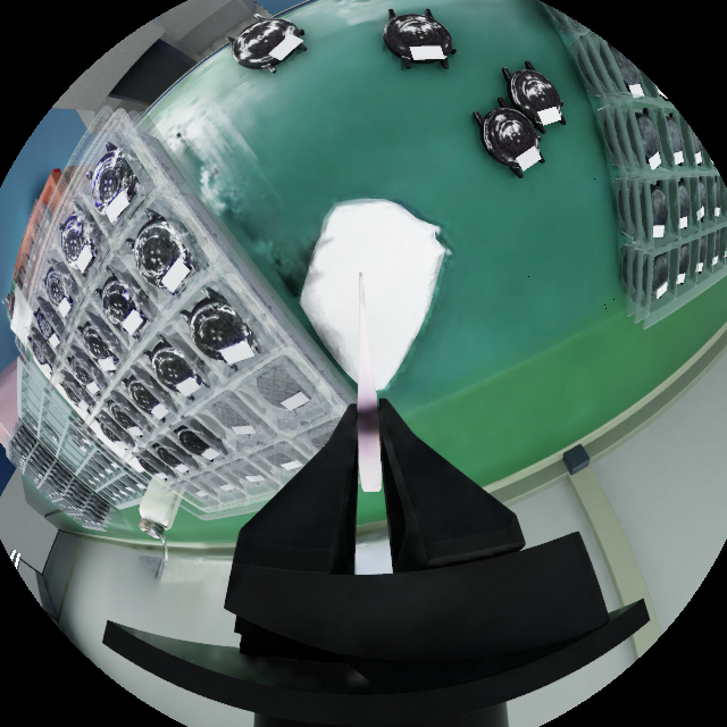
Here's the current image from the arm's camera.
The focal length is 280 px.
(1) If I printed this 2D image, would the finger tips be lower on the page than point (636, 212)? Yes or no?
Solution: Yes.
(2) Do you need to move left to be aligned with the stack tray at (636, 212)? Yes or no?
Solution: No.
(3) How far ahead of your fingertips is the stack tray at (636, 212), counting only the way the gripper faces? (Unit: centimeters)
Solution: Approx. 7.3 centimeters.
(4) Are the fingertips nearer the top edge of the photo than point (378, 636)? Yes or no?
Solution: Yes.
